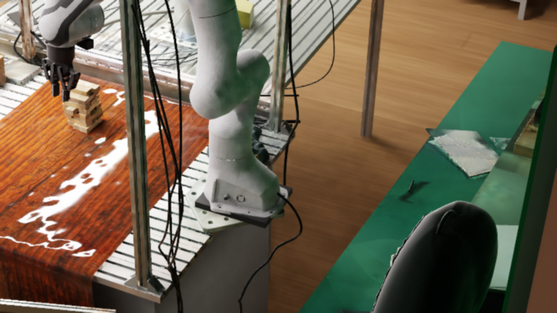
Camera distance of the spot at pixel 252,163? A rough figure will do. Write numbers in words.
two hundred seventy-two centimetres
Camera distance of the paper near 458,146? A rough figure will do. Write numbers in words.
three hundred eight centimetres
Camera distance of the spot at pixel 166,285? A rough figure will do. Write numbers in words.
two hundred fifty-three centimetres
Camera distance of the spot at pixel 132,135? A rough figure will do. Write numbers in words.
two hundred twenty-eight centimetres
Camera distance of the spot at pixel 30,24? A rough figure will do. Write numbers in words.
three hundred thirty-one centimetres
